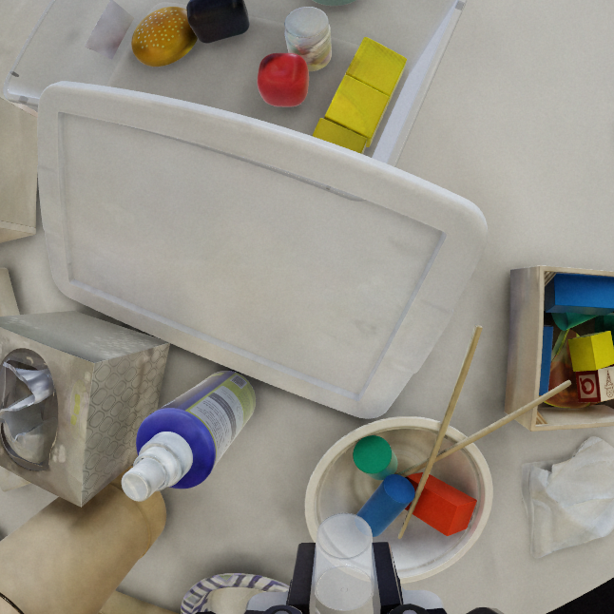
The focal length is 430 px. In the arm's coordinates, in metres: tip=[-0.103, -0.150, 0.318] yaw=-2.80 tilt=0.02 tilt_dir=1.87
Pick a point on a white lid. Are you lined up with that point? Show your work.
White lid: at (146, 215)
Where the gripper would land: (341, 408)
Gap right in the image: about -0.141 m
Gap up in the image: about 0.157 m
Image right, in the arm's axes = (cos(yaw), sin(yaw)) = (cos(-2.80), sin(-2.80)) = (-0.942, -0.335)
Image up, in the arm's axes = (-sin(yaw), cos(yaw)) = (0.335, -0.942)
Move = gap right * image right + gap up * image up = -0.141 * (-0.942, -0.335) + 0.157 * (0.335, -0.942) = (0.185, -0.101) m
Goal = tip + move = (-0.103, -0.150) + (0.185, -0.101) = (0.082, -0.251) m
Length of the move = sqrt(0.185^2 + (-0.101)^2) = 0.211 m
Lined up (within 0.02 m)? 0.211 >= 0.02, so no
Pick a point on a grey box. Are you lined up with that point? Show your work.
Grey box: at (35, 374)
Where the gripper would land: (341, 408)
Gap right in the image: about -0.206 m
Gap up in the image: about 0.050 m
Image right, in the arm's axes = (cos(yaw), sin(yaw)) = (cos(-2.80), sin(-2.80)) = (-0.942, -0.335)
Image up, in the arm's axes = (-sin(yaw), cos(yaw)) = (0.335, -0.942)
Move = gap right * image right + gap up * image up = -0.206 * (-0.942, -0.335) + 0.050 * (0.335, -0.942) = (0.211, 0.022) m
Goal = tip + move = (-0.103, -0.150) + (0.211, 0.022) = (0.108, -0.128) m
Length of the move = sqrt(0.211^2 + 0.022^2) = 0.212 m
Lined up (within 0.02 m)? 0.212 >= 0.02, so no
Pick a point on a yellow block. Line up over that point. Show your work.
Yellow block: at (359, 100)
Where the gripper would land: (341, 408)
Gap right in the image: about 0.013 m
Gap up in the image: about 0.258 m
Image right, in the arm's axes = (cos(yaw), sin(yaw)) = (cos(-2.80), sin(-2.80)) = (-0.942, -0.335)
Image up, in the arm's axes = (-sin(yaw), cos(yaw)) = (0.335, -0.942)
Move = gap right * image right + gap up * image up = 0.013 * (-0.942, -0.335) + 0.258 * (0.335, -0.942) = (0.074, -0.247) m
Goal = tip + move = (-0.103, -0.150) + (0.074, -0.247) = (-0.029, -0.397) m
Length of the move = sqrt(0.074^2 + (-0.247)^2) = 0.258 m
Lined up to begin with (within 0.02 m)? 0.258 >= 0.02, so no
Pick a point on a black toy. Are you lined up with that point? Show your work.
Black toy: at (207, 22)
Where the gripper would land: (341, 408)
Gap right in the image: about -0.118 m
Gap up in the image: about 0.343 m
Image right, in the arm's axes = (cos(yaw), sin(yaw)) = (cos(-2.80), sin(-2.80)) = (-0.942, -0.335)
Image up, in the arm's axes = (-sin(yaw), cos(yaw)) = (0.335, -0.942)
Move = gap right * image right + gap up * image up = -0.118 * (-0.942, -0.335) + 0.343 * (0.335, -0.942) = (0.226, -0.284) m
Goal = tip + move = (-0.103, -0.150) + (0.226, -0.284) = (0.123, -0.434) m
Length of the move = sqrt(0.226^2 + (-0.284)^2) = 0.363 m
Lined up (within 0.02 m)? 0.363 >= 0.02, so no
